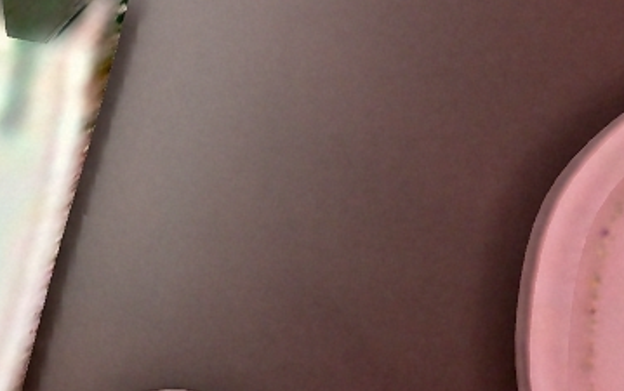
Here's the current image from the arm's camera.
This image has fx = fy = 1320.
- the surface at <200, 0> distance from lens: 16.7 centimetres
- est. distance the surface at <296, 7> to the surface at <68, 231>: 4.0 centimetres
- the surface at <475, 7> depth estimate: 17.0 centimetres
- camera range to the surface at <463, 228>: 17.0 centimetres
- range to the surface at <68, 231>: 16.6 centimetres
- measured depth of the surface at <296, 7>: 16.8 centimetres
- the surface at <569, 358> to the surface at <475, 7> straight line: 4.6 centimetres
